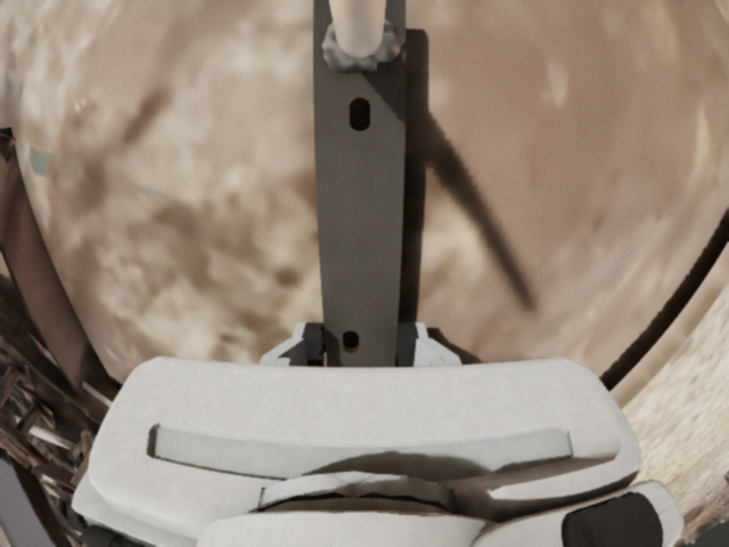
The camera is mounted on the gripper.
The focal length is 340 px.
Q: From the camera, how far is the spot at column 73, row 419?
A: 25.3cm or so.
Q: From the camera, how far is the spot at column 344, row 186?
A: 14.2cm or so.
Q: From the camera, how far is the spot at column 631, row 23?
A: 11.6cm or so.
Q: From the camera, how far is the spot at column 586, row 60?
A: 13.1cm or so.
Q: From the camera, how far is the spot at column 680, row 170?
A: 15.2cm or so.
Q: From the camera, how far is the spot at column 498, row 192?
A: 16.5cm or so.
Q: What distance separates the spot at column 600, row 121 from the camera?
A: 14.5cm from the camera.
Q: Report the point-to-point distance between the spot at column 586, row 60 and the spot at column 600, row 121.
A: Around 3.6cm.
